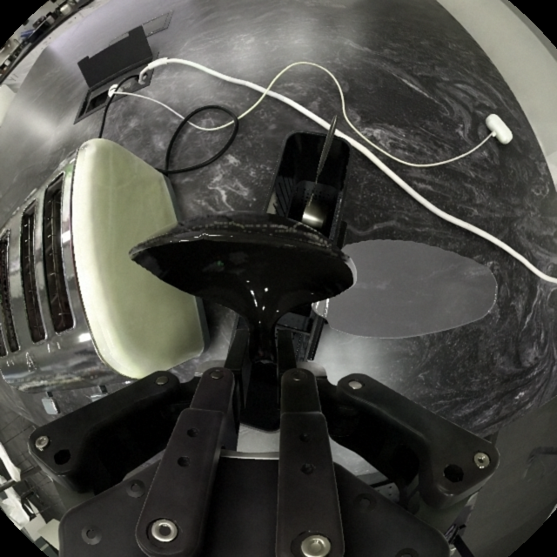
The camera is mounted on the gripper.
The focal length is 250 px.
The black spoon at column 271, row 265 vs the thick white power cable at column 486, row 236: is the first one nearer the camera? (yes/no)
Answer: Yes
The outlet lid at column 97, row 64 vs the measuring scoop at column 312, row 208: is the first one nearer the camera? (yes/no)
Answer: No
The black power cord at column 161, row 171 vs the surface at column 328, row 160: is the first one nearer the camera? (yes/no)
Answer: No
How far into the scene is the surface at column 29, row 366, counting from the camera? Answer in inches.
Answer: Approximately 5.7 inches
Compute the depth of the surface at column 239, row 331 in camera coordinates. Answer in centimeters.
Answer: Approximately 11.9 centimeters
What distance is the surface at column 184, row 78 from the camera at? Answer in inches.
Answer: Approximately 13.0 inches
